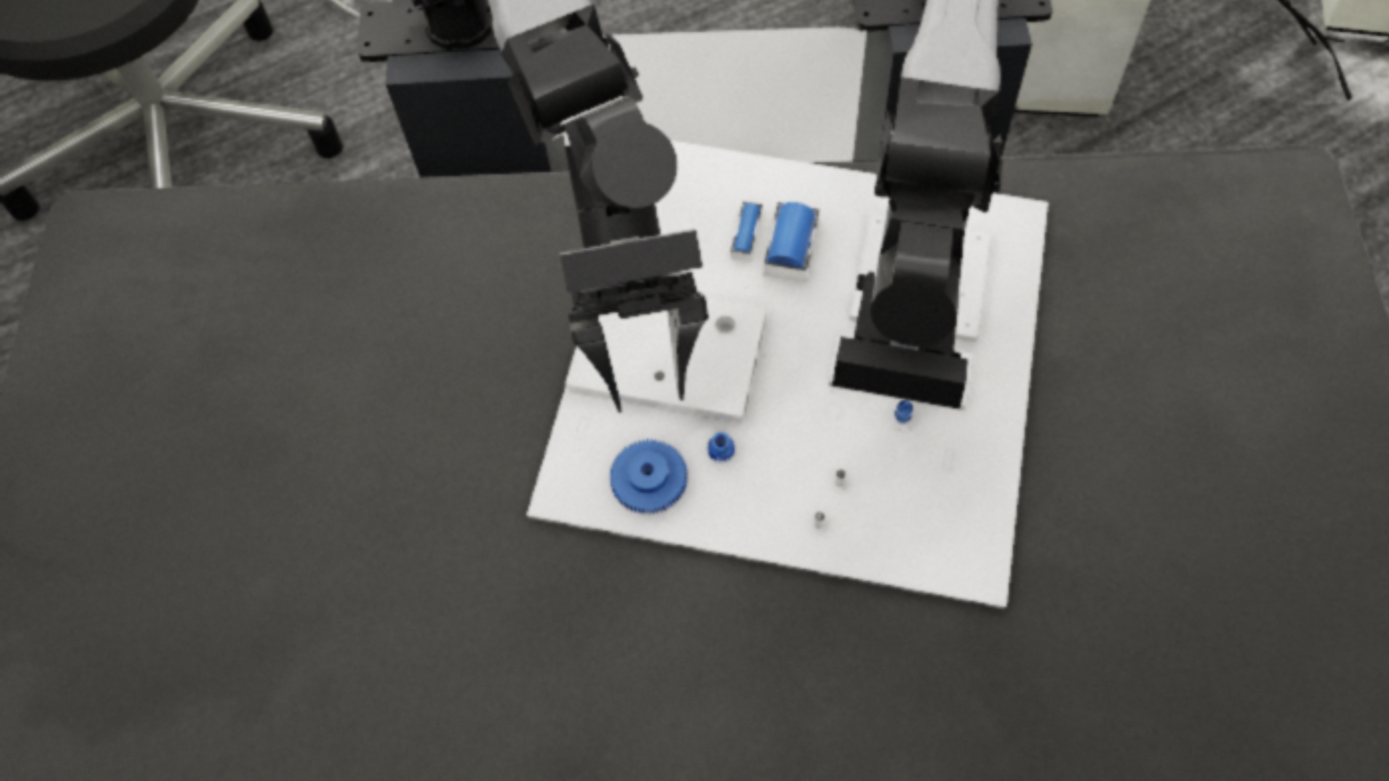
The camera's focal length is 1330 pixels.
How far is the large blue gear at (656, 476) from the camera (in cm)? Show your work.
Physical span ≈ 6.2 cm
Opposite edges: (610, 476), (687, 476)
Apparent span = 687 − 610 = 77 px
Depth = focal length × physical span / apparent span = 1330 × 6.2 / 77 = 107.1 cm
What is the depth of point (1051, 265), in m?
1.196
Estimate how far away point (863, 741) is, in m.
0.981
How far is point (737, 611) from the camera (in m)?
1.031
